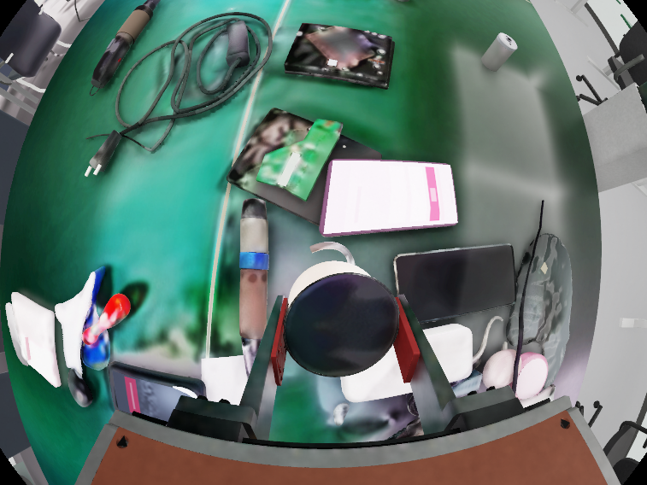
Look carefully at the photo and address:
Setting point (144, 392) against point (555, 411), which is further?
point (144, 392)

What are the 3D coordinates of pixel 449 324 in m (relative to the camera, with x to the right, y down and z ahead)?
(0.143, 0.094, 0.269)

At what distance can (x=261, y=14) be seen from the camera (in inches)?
12.48

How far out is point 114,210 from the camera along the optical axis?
284 mm

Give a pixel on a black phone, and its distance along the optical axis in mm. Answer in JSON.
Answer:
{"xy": [479, 272], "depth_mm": 273}

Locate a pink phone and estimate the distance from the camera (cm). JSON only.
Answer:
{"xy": [408, 186], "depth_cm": 27.1}

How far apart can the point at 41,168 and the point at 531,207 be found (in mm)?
851

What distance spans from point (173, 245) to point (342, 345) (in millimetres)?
254

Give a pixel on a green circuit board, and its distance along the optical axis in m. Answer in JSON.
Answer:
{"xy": [289, 163], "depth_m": 0.268}

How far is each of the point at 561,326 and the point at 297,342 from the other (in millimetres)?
411

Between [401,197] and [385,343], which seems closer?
[385,343]

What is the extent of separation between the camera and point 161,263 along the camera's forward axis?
0.915 ft

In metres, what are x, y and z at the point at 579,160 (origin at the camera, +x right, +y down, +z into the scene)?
(0.461, -0.149, 0.302)

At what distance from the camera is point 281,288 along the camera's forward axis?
27.8 centimetres

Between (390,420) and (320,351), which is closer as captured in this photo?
(320,351)

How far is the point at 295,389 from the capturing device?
0.268m

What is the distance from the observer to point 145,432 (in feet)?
0.162

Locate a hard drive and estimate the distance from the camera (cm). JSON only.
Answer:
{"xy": [324, 50], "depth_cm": 29.2}

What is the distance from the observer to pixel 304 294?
0.391 ft

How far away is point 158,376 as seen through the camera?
0.828 ft

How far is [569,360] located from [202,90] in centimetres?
69.8
